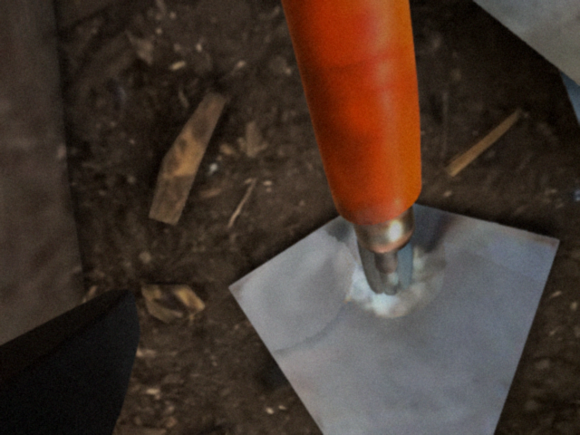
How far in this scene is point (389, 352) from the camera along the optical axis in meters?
0.24

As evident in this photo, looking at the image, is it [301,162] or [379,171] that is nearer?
[379,171]

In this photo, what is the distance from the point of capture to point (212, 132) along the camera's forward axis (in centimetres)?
20.7

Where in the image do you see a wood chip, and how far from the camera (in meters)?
[186,304], 0.240 meters

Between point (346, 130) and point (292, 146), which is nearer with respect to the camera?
point (346, 130)

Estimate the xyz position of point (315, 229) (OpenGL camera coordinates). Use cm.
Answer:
(1.0, -0.5, -22.8)

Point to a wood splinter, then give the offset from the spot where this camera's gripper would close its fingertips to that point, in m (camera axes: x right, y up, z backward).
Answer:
(516,114), offset (0.065, 0.052, -0.094)

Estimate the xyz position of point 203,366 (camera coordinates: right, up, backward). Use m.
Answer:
(-0.039, -0.067, -0.258)

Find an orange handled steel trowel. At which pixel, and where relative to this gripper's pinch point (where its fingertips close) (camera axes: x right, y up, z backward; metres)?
[358,323], offset (0.014, -0.028, -0.131)

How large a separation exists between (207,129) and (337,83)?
85mm

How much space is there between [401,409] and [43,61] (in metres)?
0.20

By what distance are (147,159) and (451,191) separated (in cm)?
11.7

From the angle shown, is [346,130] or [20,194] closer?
[346,130]

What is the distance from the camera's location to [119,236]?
23.5 centimetres

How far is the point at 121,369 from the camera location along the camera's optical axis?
100 mm

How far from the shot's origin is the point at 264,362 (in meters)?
0.26

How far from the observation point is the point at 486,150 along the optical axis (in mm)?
211

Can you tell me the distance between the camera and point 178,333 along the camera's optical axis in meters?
0.25

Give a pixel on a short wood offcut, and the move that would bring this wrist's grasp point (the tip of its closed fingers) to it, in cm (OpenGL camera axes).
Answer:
(170, 169), offset (-5.8, 3.4, -10.3)

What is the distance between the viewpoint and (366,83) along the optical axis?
13.2 centimetres

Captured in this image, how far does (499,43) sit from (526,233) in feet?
0.23
